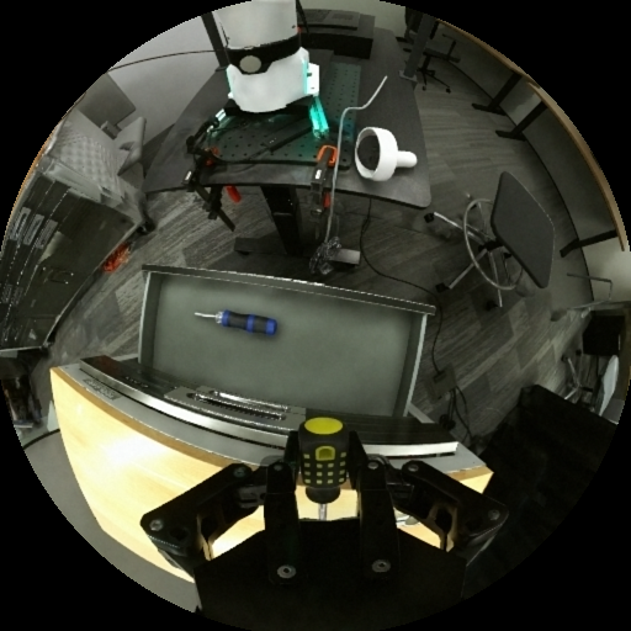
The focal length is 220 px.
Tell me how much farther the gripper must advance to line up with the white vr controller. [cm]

16.5 cm

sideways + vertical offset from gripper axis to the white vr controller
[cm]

Right 9.7 cm, up 34.2 cm

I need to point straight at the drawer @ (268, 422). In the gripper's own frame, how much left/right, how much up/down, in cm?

Left 6.5 cm, down 4.7 cm

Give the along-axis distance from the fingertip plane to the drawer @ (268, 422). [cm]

12.1 cm

